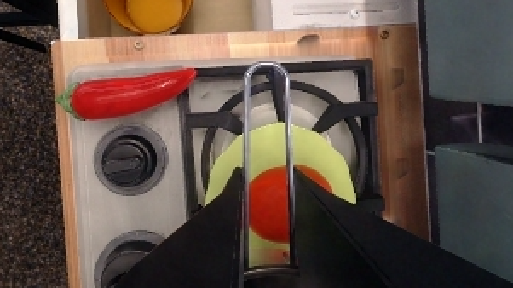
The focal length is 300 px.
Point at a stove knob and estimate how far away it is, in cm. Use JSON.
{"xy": [118, 161], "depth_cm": 18.4}
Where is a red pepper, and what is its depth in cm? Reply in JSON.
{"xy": [77, 97], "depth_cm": 17.9}
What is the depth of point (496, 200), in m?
0.137
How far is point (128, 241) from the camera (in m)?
0.203
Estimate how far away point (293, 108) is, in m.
0.212
